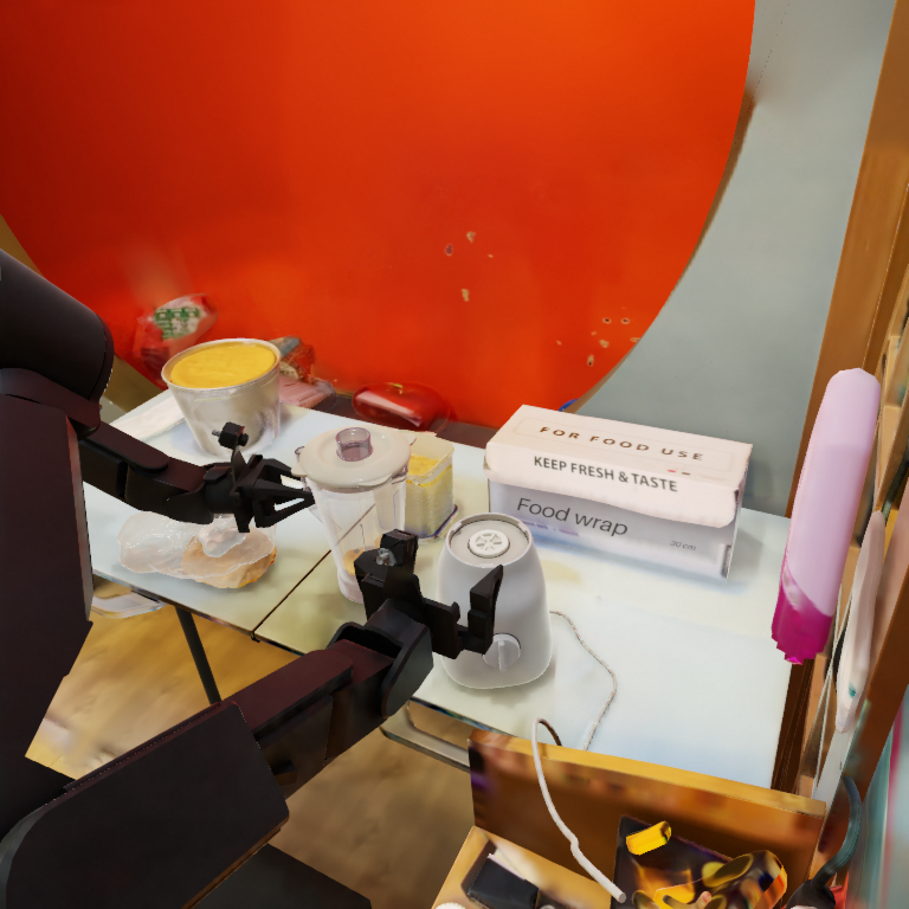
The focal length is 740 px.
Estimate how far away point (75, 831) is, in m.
0.348
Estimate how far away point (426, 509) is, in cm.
108.3
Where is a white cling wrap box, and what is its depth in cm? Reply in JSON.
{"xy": [636, 502], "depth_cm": 96.4}
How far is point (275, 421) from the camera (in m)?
1.366
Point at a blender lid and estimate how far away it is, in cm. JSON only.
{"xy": [375, 469], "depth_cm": 87.9}
